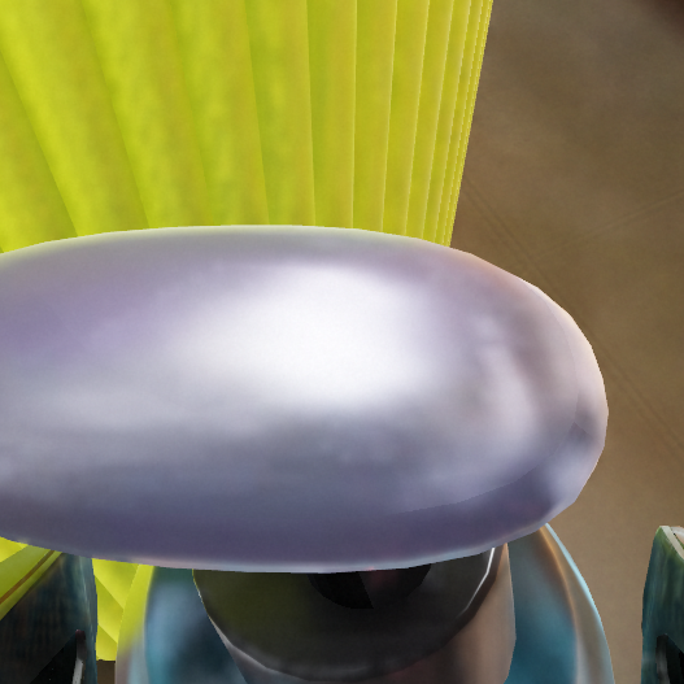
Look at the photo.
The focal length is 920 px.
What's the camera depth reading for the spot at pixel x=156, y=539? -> 0.065 meters.
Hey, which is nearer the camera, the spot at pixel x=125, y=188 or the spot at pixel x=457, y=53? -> The spot at pixel x=125, y=188.
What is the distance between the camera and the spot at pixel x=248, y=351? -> 0.068 meters.
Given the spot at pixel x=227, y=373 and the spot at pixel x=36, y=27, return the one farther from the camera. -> The spot at pixel x=36, y=27.
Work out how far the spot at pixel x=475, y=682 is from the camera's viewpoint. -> 0.100 meters.
